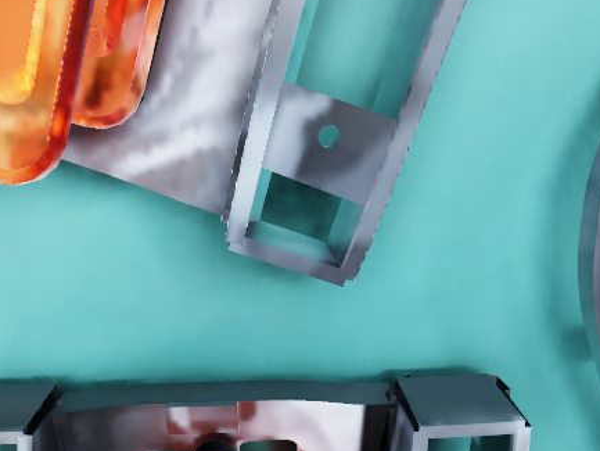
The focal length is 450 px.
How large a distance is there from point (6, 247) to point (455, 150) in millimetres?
80

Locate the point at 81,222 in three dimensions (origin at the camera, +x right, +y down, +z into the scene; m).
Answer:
(-0.039, 0.000, 0.077)

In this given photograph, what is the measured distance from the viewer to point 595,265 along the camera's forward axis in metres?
0.071

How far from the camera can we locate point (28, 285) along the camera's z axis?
79mm

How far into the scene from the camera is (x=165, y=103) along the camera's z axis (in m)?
0.065

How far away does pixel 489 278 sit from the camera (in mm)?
87

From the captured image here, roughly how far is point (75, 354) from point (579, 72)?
0.101m

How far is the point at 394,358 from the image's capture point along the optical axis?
0.089m

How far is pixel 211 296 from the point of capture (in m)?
0.083

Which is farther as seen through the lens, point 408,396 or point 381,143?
point 408,396

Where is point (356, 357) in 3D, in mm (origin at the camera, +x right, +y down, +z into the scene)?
(11, 26, 89)

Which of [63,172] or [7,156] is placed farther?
[63,172]

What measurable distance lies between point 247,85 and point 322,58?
0.016 meters

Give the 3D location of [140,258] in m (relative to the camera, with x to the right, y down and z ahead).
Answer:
(-0.029, 0.006, 0.080)

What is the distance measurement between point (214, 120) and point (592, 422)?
0.323 ft

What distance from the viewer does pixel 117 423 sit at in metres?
0.077

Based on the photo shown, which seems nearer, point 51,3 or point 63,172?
point 51,3

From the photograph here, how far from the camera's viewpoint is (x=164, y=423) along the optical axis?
78 millimetres

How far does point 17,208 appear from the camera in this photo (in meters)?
0.076

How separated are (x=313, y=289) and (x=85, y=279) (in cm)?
4.2

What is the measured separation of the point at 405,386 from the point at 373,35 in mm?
59
